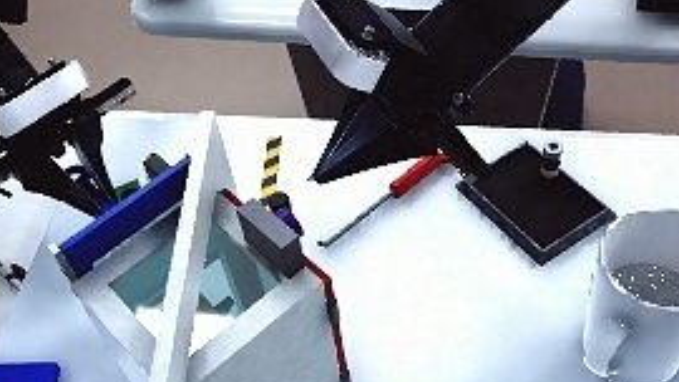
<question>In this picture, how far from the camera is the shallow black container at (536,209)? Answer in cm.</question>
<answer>74.1 centimetres</answer>
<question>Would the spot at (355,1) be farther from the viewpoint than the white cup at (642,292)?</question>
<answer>no</answer>
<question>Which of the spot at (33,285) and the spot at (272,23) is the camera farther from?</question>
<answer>the spot at (272,23)</answer>
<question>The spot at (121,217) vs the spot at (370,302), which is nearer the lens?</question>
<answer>the spot at (121,217)</answer>
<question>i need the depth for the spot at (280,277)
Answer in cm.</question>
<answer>51.6 centimetres</answer>
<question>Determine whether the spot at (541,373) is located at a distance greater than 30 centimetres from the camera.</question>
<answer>yes</answer>
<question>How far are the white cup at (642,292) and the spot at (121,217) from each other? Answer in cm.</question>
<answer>37.2 centimetres</answer>
